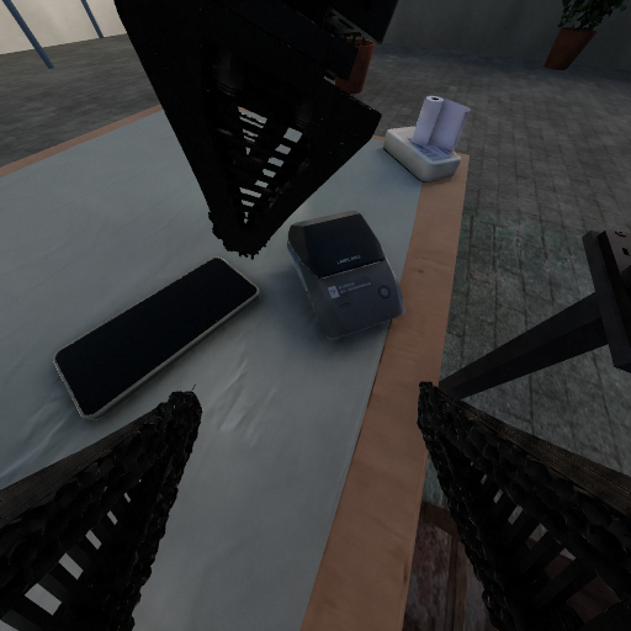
### What is the distance between the camera and the white paper roll at [435, 117], in centimetres? Roughly is fine. Tell me briefly.
That's 36 cm.

### How far does the white box at [436, 164] lie from the point of view of this shot, in centimetres? Roughly is fine. Tell me briefly.
It's about 35 cm away.

### I need to know which of the surface at [300, 578] and the surface at [627, 593] is farther from the camera. Tell me briefly.
That would be the surface at [300, 578].

### What distance separates the surface at [297, 618] from the camera, in centimetres? Roughly is fine. Tell me briefly.
Its depth is about 12 cm.

### From the camera, how far is the surface at [588, 614], in centimetres? Roughly is fine. Tell me briefly.
It's roughly 28 cm from the lens.

### What is the depth value of the gray portable printer at [343, 285], in centimetres? Roughly is fine. Tell me briefly.
That's 20 cm.

### In the actual world, the black phone at [181, 306] is how far from the surface at [349, 354], in centimetres? Roughly is fine. Tell me briefly.
roughly 17 cm

### Say the depth of the black phone at [181, 306]. In centimetres, please. Roughly is fine. Tell me briefly.
The camera is 22 cm from the black phone at [181, 306].

